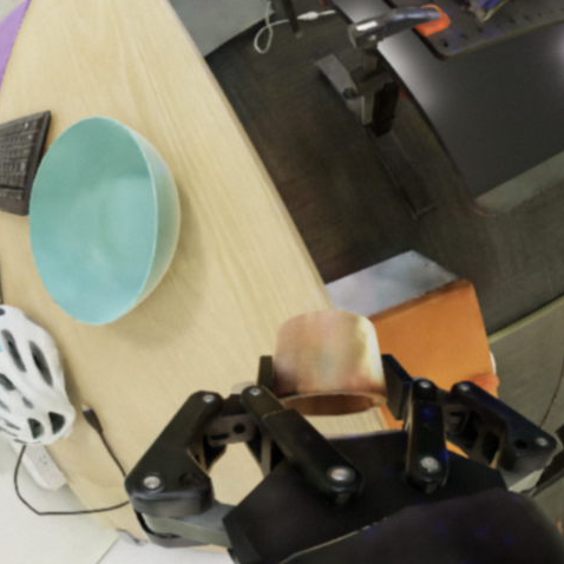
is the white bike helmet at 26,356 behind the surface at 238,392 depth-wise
yep
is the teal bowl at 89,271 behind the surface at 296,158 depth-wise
nope
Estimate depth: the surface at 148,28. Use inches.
8.5 in
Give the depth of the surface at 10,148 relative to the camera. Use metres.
0.274 m
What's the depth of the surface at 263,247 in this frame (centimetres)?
23.6 cm
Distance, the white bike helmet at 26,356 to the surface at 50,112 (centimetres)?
31.2 cm
